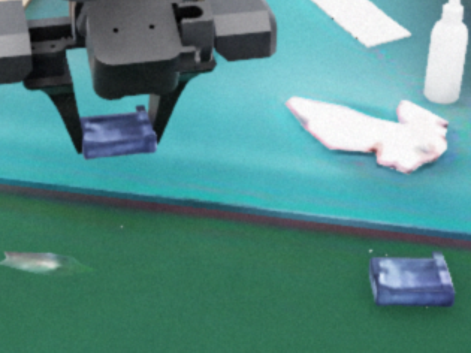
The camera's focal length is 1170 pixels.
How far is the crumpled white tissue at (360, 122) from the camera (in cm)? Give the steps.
True size ≈ 12.7 cm
Edge pixels: (288, 99), (445, 149)
Size in pixels = sqrt((445 - 288)^2 + (149 - 99)^2) = 165 px
Depth = focal length * true size / size in pixels = 1170 * 12.7 / 165 = 90.1 cm
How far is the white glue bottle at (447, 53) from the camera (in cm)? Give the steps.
True size ≈ 2.7 cm
Edge pixels: (429, 51), (464, 56)
Size in pixels = sqrt((464 - 429)^2 + (56 - 51)^2) = 35 px
Depth = focal length * true size / size in pixels = 1170 * 2.7 / 35 = 90.3 cm
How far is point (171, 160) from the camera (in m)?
0.843
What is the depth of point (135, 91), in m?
0.642
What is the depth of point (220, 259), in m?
0.754
